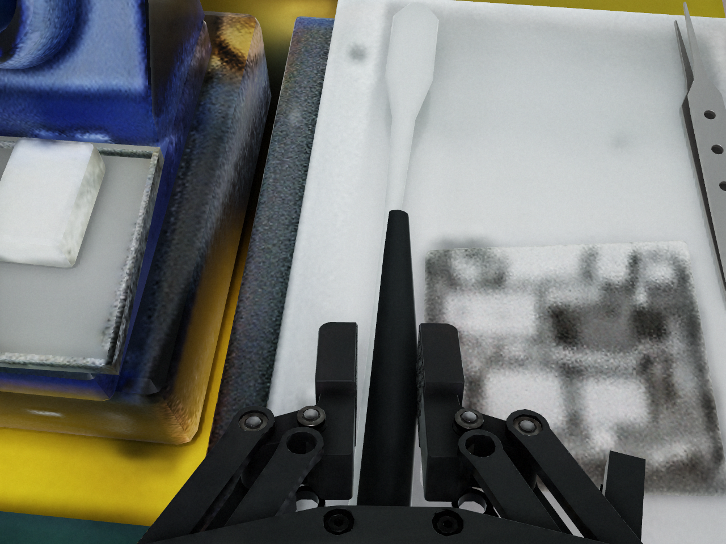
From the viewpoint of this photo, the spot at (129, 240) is 19.9 centimeters away.
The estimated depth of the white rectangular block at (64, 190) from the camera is 19.2 centimeters.
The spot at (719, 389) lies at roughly 18.4 centimeters from the camera.
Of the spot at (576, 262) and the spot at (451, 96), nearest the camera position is the spot at (576, 262).
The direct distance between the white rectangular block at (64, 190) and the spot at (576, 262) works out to 13.3 centimeters.
